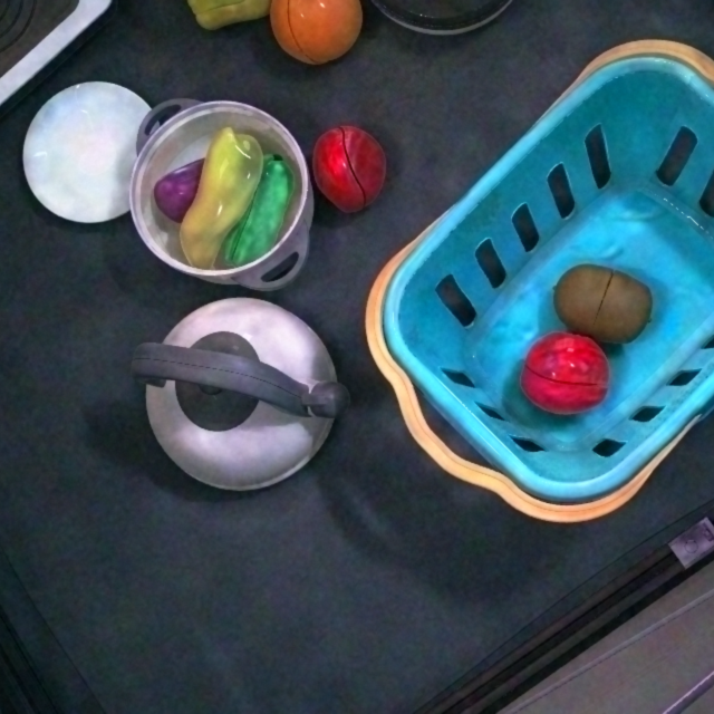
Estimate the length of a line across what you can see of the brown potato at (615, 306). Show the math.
Actual size ≈ 6.2 cm
Edge pixels: (554, 291), (650, 315)
Apparent size = √((650 − 554)² + (315 − 291)²) = 99 px
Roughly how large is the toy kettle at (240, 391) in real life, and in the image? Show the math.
Actual size ≈ 12.3 cm
Edge pixels: (190, 312), (292, 475)
Apparent size = √((292 − 190)² + (475 − 312)²) = 192 px
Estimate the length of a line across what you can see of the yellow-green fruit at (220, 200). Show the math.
Actual size ≈ 3.4 cm
Edge pixels: (197, 192), (246, 209)
Apparent size = √((246 − 197)² + (209 − 192)²) = 52 px
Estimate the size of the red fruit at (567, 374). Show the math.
Actual size ≈ 5.3 cm
Edge pixels: (525, 364), (607, 384)
Apparent size = √((607 − 525)² + (384 − 364)²) = 84 px
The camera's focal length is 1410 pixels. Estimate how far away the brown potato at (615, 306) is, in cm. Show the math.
Depth = focal length × actual size / apparent size = 1410 × 6.2 / 99 = 88.3 cm
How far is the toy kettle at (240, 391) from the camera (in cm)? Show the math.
Depth = focal length × actual size / apparent size = 1410 × 12.3 / 192 = 90.3 cm
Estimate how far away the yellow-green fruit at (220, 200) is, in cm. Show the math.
Depth = focal length × actual size / apparent size = 1410 × 3.4 / 52 = 92.2 cm
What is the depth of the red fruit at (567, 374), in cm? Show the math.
Depth = focal length × actual size / apparent size = 1410 × 5.3 / 84 = 89.0 cm
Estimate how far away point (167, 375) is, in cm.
83.0
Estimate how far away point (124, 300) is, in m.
0.965
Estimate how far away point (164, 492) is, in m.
0.938
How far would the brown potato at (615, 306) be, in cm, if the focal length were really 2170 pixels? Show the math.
Depth = focal length × actual size / apparent size = 2170 × 6.2 / 99 = 135.9 cm
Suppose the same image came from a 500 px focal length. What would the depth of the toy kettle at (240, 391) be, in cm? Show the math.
Depth = focal length × actual size / apparent size = 500 × 12.3 / 192 = 32.0 cm
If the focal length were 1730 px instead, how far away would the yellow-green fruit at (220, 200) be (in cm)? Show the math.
Depth = focal length × actual size / apparent size = 1730 × 3.4 / 52 = 113.1 cm
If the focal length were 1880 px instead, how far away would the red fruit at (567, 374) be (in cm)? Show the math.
Depth = focal length × actual size / apparent size = 1880 × 5.3 / 84 = 118.6 cm
